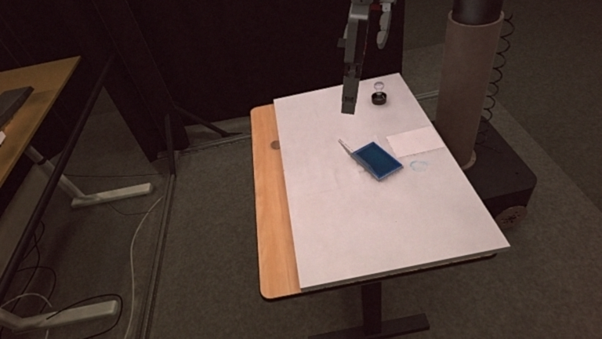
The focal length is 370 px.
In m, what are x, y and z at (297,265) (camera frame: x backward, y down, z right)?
(-0.901, 0.232, -0.009)

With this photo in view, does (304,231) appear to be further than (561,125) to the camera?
No

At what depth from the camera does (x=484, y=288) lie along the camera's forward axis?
4.585 feet

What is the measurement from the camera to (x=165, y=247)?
1.762 meters

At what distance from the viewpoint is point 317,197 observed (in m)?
1.044

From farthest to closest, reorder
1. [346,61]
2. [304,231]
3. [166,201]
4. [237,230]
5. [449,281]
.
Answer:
1. [166,201]
2. [237,230]
3. [449,281]
4. [304,231]
5. [346,61]

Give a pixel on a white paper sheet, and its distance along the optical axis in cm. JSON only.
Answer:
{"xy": [423, 142], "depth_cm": 113.4}

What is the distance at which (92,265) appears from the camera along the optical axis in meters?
1.753

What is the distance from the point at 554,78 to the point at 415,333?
1.804 metres

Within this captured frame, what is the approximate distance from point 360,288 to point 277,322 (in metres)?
0.501

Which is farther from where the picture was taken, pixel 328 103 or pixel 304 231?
pixel 328 103

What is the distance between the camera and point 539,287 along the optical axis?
136.9 centimetres

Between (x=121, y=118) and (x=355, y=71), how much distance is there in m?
2.260

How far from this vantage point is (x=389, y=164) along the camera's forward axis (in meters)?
1.075

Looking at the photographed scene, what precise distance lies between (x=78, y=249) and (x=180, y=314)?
2.352 ft

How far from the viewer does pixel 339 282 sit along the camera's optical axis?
2.839 feet

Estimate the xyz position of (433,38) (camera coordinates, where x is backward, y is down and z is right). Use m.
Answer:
(-2.758, -0.966, 0.978)

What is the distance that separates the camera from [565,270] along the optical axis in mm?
1399
